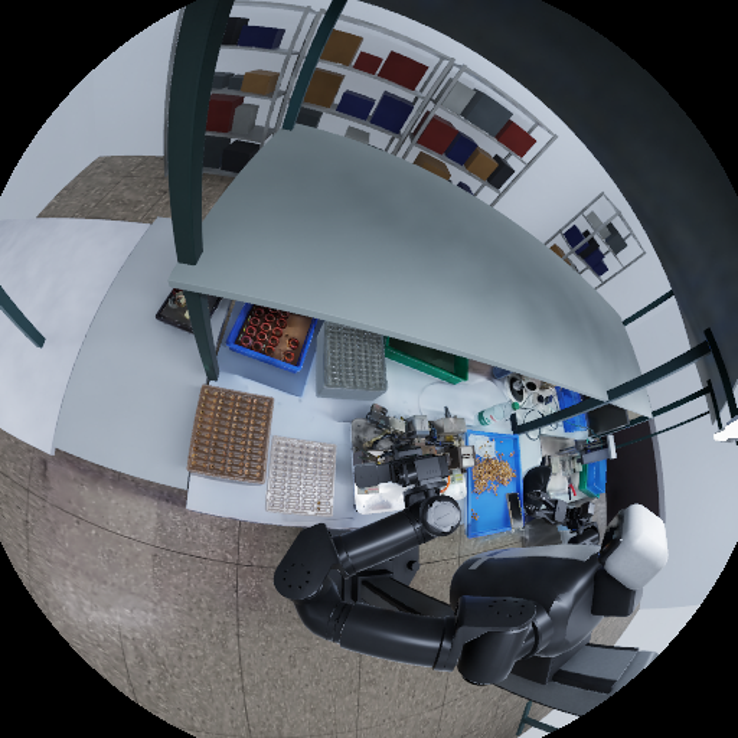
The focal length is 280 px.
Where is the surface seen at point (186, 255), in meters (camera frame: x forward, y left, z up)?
(0.329, 0.268, 0.166)

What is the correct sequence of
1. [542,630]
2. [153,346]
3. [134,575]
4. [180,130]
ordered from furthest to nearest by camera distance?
[134,575]
[153,346]
[542,630]
[180,130]

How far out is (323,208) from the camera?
0.512 m

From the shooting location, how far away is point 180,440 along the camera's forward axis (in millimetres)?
662

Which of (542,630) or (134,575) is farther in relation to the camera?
(134,575)

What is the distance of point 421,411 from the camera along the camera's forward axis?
1.031 metres

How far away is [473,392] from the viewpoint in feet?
3.876

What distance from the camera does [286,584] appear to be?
30.8 centimetres

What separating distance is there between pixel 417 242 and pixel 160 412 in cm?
83.7

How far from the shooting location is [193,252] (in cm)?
32.8

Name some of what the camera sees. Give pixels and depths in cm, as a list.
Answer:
- blue crate [280,365]: 85.1 cm
- pocket tray [297,476]: 75.2 cm
- blue tray [487,523]: 94.4 cm

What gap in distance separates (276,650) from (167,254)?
6.621 feet

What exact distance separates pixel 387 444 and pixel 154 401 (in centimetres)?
74.2

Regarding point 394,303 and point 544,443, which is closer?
point 394,303

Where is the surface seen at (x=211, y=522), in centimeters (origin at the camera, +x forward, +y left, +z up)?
(112.9, 80.7, -78.5)

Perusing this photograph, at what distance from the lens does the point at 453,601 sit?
451 mm

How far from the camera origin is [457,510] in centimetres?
42.3

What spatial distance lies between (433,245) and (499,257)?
290 mm
